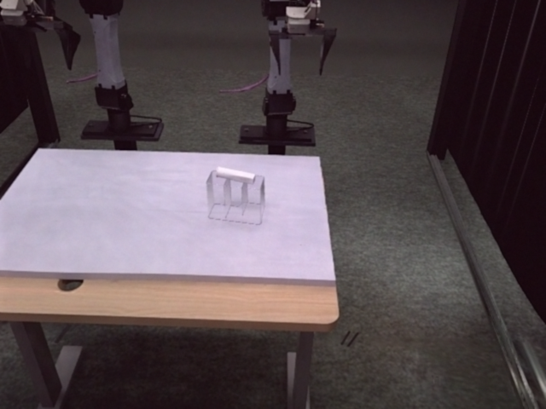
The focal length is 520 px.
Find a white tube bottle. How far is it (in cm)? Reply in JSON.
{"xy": [241, 176], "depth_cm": 117.9}
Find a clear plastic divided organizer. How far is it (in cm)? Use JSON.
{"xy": [225, 202], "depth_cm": 120.4}
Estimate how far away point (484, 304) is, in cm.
186.0
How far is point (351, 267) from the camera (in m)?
2.033
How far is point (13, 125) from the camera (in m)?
2.883
